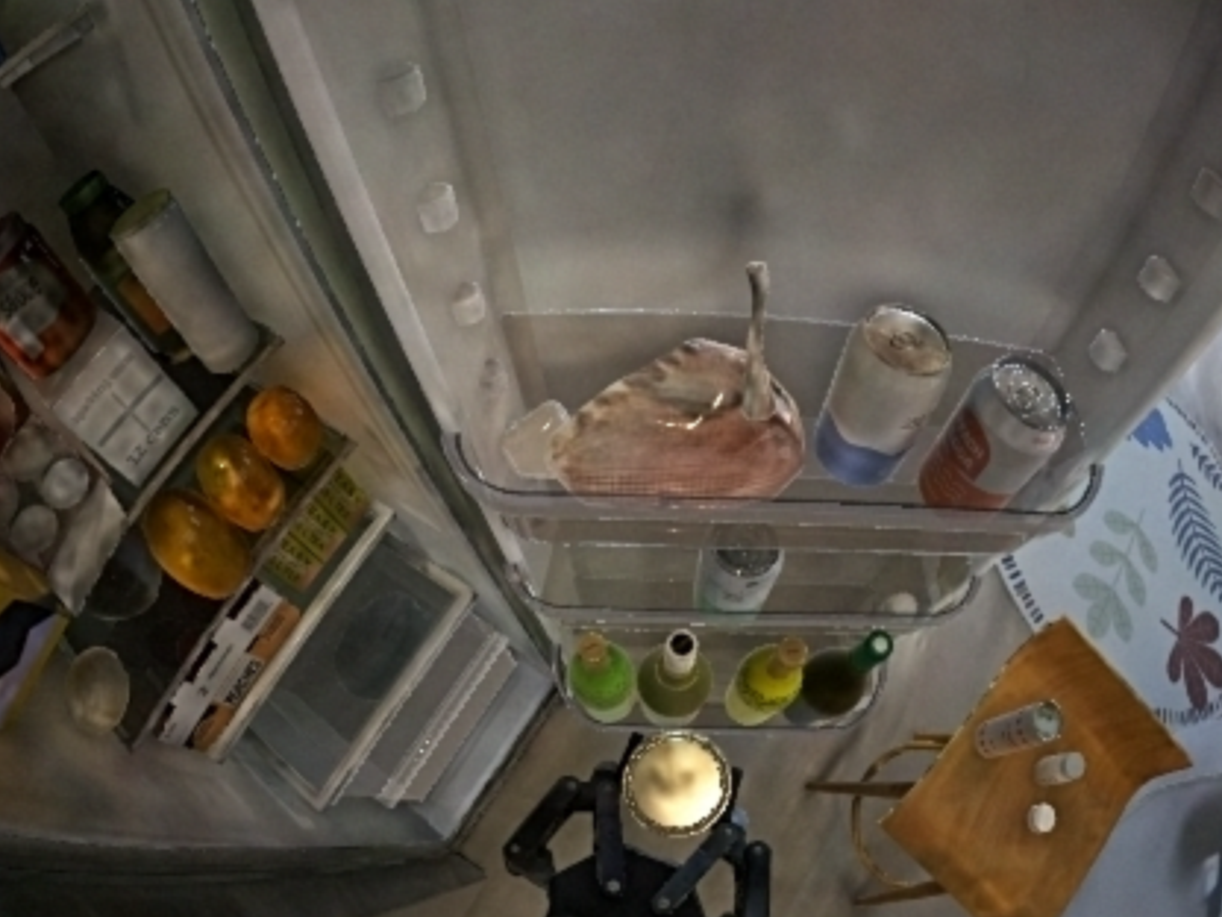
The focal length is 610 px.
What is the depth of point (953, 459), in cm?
33.7
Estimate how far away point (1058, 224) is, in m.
0.245
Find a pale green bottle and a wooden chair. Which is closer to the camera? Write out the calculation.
Pale green bottle: pixel (680, 671), depth ≈ 56.9 cm
Wooden chair: pixel (1111, 727), depth ≈ 71.0 cm
Comparison: 56.9 < 71.0
Answer: pale green bottle
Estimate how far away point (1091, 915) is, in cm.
91.2
